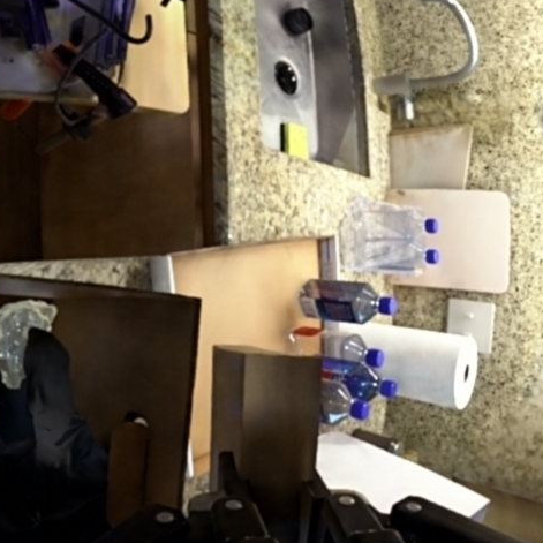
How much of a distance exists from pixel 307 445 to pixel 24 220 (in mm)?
1357

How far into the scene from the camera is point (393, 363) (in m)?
0.844

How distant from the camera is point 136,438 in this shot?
35.0 cm

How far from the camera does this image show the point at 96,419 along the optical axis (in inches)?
16.06

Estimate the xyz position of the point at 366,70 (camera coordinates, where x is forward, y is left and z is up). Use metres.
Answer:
(1.086, -0.245, 0.494)

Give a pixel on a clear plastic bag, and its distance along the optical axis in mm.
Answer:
(10, 362), 380 mm

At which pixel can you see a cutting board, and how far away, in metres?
[437,152], 1.081 metres

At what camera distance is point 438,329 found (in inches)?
43.63

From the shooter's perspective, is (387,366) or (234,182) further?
(387,366)

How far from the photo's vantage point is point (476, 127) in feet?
3.377

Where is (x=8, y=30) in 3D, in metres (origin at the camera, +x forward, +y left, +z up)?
(0.371, 0.233, 0.250)

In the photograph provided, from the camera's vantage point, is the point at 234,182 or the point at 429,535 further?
the point at 234,182

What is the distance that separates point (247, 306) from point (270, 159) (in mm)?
255

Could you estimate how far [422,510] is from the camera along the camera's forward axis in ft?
0.366

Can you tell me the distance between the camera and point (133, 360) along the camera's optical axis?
1.234ft

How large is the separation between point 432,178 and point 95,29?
85.2cm

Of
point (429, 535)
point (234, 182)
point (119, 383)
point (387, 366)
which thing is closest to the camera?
point (429, 535)

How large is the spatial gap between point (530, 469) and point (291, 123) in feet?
3.136

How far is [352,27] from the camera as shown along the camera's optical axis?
42.61 inches
